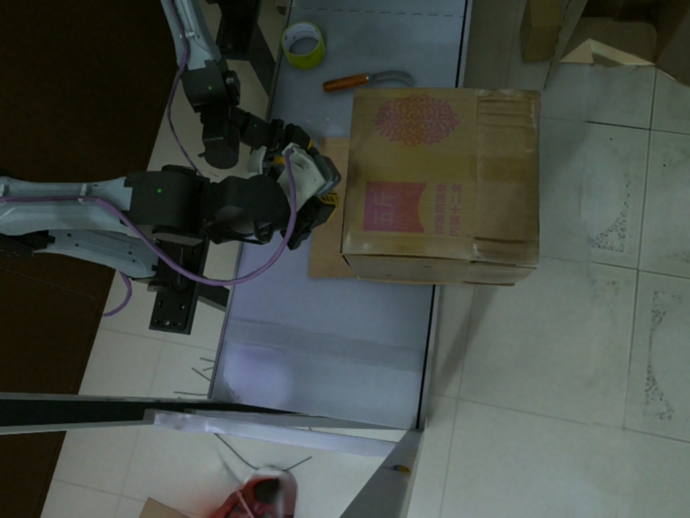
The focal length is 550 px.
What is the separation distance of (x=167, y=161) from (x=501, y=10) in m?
1.365

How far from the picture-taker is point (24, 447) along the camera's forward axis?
66.08 inches

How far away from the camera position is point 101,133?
1.782 meters

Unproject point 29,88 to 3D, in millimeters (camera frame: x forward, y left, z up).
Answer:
(1477, 818, 442)

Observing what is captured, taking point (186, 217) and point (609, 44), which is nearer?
point (186, 217)

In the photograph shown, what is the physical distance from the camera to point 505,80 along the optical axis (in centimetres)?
197.3

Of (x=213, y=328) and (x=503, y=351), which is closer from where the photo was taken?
(x=503, y=351)

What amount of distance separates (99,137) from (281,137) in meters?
1.019

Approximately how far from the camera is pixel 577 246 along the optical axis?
1.788 m

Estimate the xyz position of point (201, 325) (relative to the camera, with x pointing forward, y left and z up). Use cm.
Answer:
(191.3, 48.7, -22.8)

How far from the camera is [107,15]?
1721mm

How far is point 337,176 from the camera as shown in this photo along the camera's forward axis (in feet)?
2.322

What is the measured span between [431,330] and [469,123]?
14.78 inches

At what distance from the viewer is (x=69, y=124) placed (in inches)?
64.58

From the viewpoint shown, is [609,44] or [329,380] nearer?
[329,380]

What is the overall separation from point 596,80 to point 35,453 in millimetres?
2210

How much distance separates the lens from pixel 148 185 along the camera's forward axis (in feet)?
2.144
